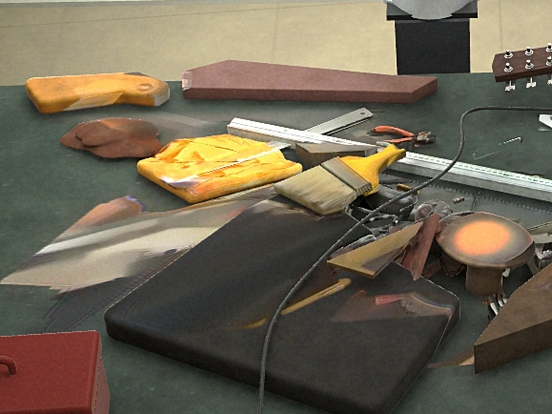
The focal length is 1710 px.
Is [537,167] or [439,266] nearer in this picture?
[439,266]

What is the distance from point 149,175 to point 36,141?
250mm

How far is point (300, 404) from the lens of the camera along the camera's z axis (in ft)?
8.024

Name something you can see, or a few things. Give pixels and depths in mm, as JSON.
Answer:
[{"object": "yellow handled paint brush", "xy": [320, 191], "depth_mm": 2717}, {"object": "flat black case", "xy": [221, 278], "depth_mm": 2605}]

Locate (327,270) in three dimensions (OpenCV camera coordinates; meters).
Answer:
(0.078, 0.097, 2.598)

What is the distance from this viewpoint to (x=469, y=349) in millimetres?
2503

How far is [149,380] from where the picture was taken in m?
2.512

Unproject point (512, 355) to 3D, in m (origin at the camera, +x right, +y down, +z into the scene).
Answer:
(0.343, 0.215, 2.467)

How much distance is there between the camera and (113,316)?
8.398 feet

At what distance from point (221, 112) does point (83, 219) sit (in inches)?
13.88

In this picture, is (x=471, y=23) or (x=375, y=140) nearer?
(x=375, y=140)

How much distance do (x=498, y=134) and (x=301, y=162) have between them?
0.338 metres

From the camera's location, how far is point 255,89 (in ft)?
9.891

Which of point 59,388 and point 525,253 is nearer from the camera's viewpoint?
point 59,388

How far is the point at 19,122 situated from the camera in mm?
3041

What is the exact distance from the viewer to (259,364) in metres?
2.453

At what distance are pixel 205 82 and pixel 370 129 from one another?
31.8 centimetres

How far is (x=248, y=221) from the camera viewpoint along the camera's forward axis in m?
2.704
